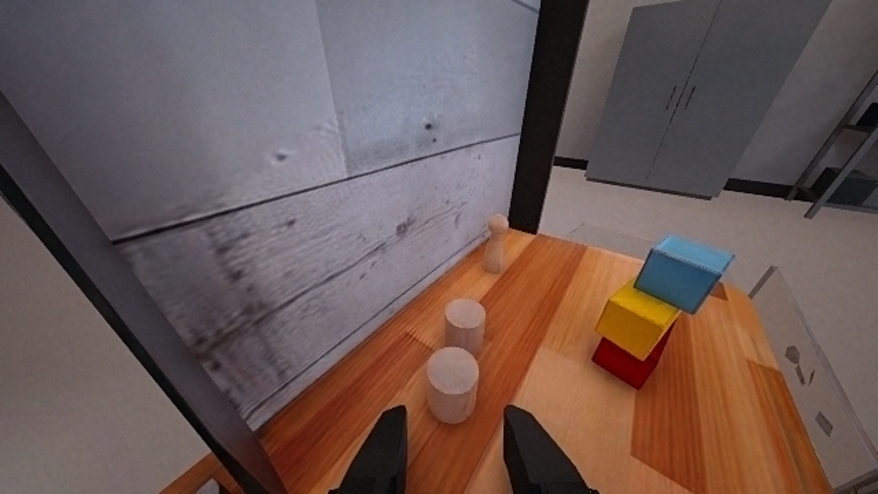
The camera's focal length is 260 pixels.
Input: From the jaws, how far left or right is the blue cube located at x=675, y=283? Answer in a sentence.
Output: Measured left/right from the fingertips, the blue cube located at x=675, y=283 sits 4.8 inches right.
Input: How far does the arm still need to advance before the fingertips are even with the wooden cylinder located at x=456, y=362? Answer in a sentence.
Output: Projected onto the approach axis, the distance from the fingertips to the wooden cylinder located at x=456, y=362 comes to 1.2 inches.
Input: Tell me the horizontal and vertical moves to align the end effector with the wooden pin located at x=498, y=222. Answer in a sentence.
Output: For the TCP to aim directly at the wooden pin, the required in-plane correction is 1.9 inches right and 3.6 inches up.
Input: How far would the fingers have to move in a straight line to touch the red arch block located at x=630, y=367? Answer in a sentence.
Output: The straight-line distance between the gripper tips and the red arch block located at x=630, y=367 is 4.8 inches.
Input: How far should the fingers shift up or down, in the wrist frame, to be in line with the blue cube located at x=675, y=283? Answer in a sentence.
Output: According to the wrist camera, the blue cube located at x=675, y=283 sits relative to the claw's center line at 2.3 inches up.
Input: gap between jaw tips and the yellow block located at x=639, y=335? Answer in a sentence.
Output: The yellow block located at x=639, y=335 lies roughly 4.5 inches from the fingertips.
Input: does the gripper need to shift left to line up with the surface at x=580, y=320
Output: no
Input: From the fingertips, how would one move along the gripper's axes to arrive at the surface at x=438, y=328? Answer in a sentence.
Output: Seen from the gripper's frame, the fingertips reach the surface at x=438, y=328 by moving 0.3 inches left, 0.3 inches up and 3.6 inches forward.
